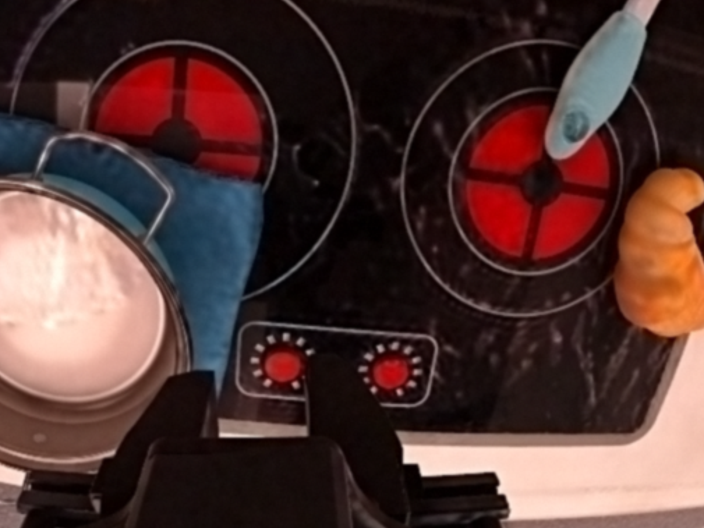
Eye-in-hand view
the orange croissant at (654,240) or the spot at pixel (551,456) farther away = the spot at pixel (551,456)
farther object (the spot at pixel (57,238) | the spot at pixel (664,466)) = the spot at pixel (664,466)
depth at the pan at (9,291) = 0.18 m
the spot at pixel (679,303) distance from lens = 0.18 m
